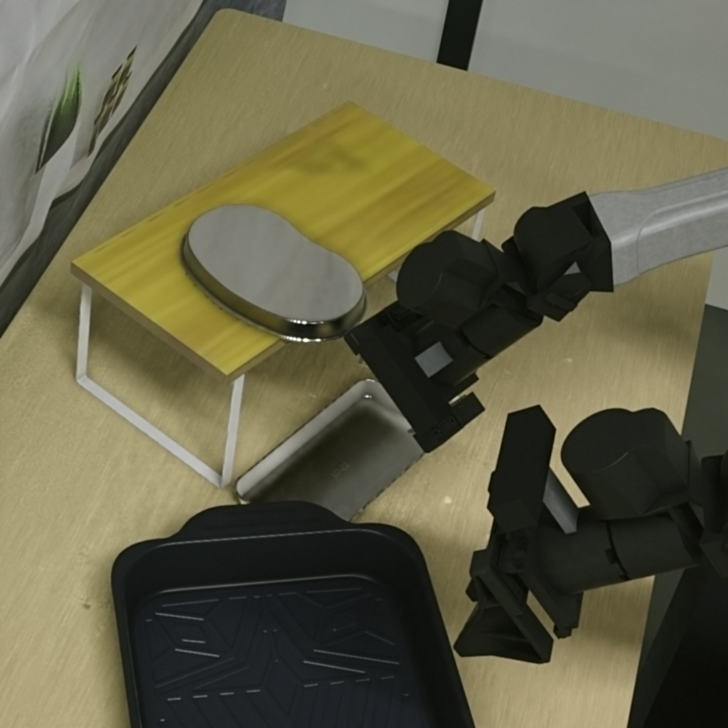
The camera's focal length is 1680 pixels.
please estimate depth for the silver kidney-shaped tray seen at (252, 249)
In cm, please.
158
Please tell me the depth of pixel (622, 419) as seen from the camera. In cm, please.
109
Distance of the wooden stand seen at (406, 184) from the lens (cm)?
172
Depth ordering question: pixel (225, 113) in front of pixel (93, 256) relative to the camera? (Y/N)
N
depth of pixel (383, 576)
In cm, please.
155
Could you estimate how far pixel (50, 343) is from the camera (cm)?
172
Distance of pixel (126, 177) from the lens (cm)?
193
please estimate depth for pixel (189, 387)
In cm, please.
170
